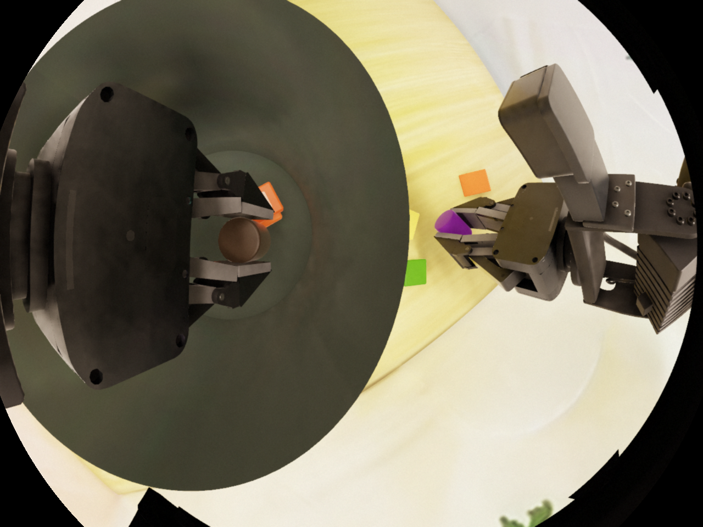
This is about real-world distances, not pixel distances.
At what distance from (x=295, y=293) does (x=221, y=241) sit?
11.2 centimetres

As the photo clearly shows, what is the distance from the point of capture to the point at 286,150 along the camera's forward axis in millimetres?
194

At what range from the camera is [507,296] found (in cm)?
31.1

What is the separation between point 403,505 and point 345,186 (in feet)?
0.753

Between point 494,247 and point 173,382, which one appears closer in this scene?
point 173,382

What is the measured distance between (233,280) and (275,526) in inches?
10.13

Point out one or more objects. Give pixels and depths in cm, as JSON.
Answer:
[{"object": "dark round block", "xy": [239, 248], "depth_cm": 14.3}, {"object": "purple round block", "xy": [456, 225], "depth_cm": 24.7}, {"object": "orange block", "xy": [475, 181], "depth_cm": 31.3}]

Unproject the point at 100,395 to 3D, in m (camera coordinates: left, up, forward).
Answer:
(0.127, -0.067, 0.074)

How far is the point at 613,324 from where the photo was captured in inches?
6.02

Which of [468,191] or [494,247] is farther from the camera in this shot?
[468,191]

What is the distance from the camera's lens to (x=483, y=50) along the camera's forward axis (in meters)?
0.313

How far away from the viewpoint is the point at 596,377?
131 millimetres

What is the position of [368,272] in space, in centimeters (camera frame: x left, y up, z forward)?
(-0.6, -0.3, 9.4)

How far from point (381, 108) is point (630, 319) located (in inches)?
11.15

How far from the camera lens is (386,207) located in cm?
7.9

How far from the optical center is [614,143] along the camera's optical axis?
206 millimetres

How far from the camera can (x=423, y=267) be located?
0.299m
